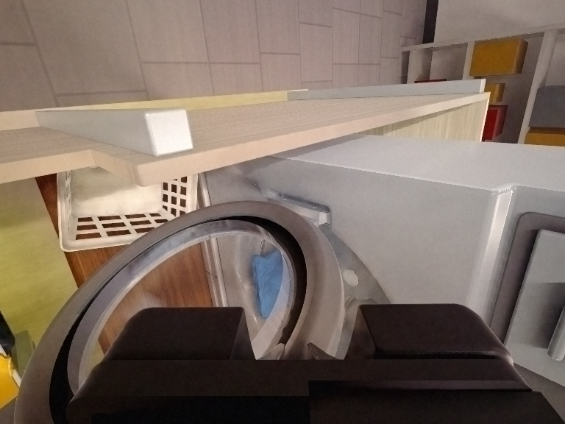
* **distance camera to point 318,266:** 19.8 cm
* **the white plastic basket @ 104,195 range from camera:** 36.4 cm
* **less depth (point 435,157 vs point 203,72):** Point 435,157
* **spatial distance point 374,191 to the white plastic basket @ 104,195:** 32.7 cm
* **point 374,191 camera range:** 22.5 cm
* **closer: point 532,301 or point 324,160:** Point 532,301
